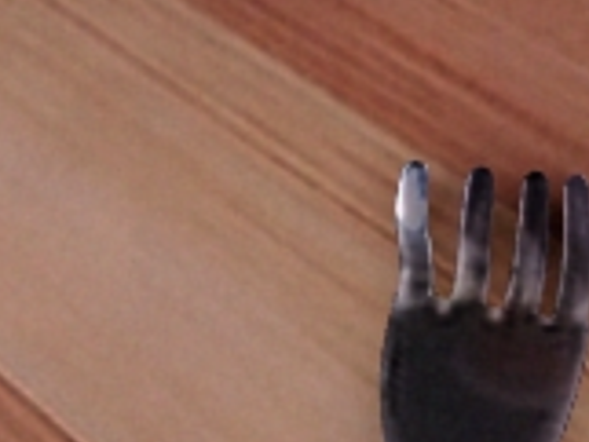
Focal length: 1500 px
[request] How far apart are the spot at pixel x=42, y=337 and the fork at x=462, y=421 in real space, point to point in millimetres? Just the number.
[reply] 57
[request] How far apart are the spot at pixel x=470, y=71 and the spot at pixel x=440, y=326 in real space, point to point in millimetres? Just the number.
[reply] 41
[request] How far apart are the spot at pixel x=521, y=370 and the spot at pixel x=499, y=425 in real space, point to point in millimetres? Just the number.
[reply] 8
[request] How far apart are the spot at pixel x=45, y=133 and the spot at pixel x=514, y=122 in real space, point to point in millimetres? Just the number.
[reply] 67
